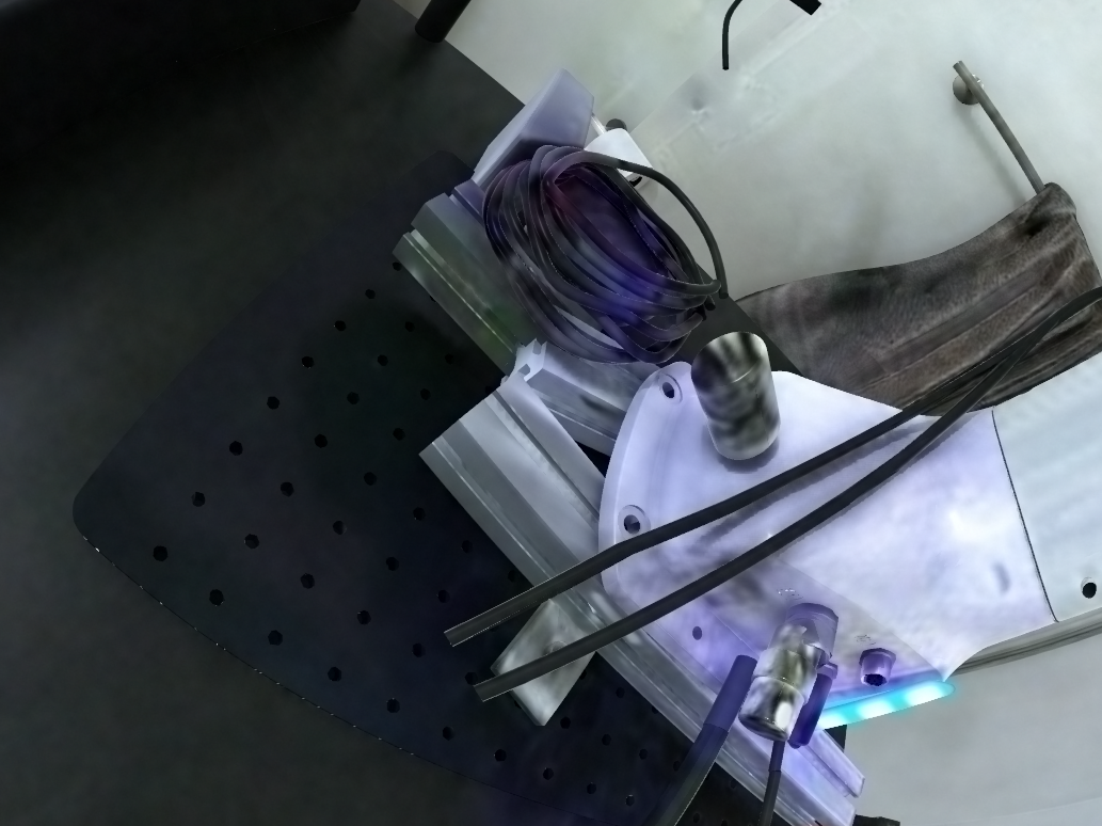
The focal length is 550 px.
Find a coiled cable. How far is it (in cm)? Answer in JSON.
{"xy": [536, 247], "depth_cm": 22.6}
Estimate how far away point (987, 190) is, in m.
0.710
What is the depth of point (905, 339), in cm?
79.5
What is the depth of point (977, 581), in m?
0.174
